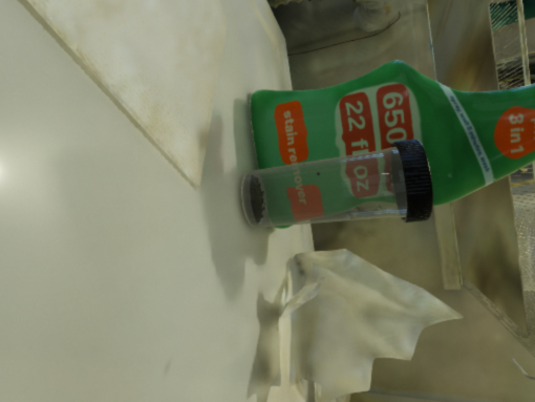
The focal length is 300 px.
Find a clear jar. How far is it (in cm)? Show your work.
Pixel: (358, 178)
Edge pixels: (241, 193), (404, 181)
Span in pixels = √((404 - 241)² + (193 - 181)²) = 163 px
Physical span ≈ 9.5 cm
Depth = focal length · physical span / span in pixels = 300 · 9.5 / 163 = 17.5 cm
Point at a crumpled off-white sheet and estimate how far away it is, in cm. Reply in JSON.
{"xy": [335, 353], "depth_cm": 30.0}
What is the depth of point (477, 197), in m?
0.52
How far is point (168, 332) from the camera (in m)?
0.11
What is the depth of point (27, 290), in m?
0.07
